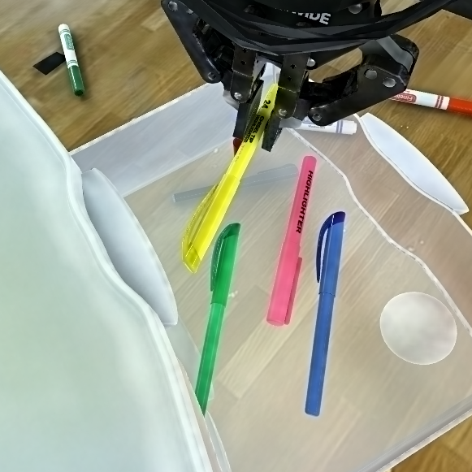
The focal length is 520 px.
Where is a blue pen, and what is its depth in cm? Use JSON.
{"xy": [320, 360], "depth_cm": 31.7}
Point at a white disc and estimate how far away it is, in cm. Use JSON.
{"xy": [414, 341], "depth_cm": 29.1}
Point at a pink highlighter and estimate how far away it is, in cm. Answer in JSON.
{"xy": [288, 284], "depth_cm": 34.4}
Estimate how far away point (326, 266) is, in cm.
34.8
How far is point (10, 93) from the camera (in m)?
0.27
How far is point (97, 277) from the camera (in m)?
0.20
